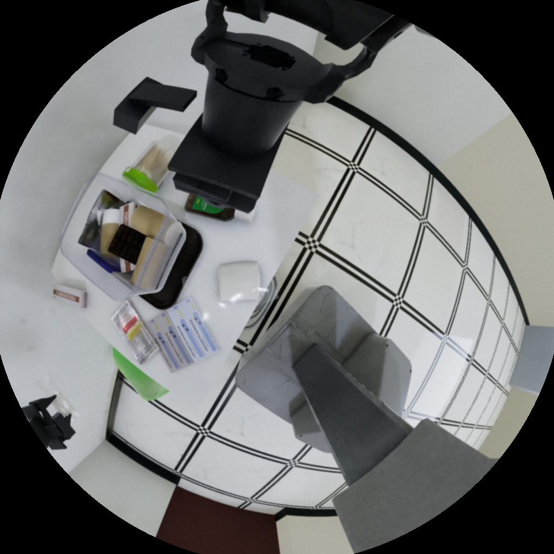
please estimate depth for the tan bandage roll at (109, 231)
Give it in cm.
22.0 centimetres.
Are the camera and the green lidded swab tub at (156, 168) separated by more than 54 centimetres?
No.
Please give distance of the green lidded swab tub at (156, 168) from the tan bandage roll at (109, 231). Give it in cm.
11.9 centimetres.
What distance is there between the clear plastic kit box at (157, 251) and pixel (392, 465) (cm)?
37.0 centimetres.
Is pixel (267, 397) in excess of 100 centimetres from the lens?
No.
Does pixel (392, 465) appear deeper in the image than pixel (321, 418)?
No.
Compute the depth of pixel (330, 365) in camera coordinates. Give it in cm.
46.2 centimetres.
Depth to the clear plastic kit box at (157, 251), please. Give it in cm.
19.7 centimetres.
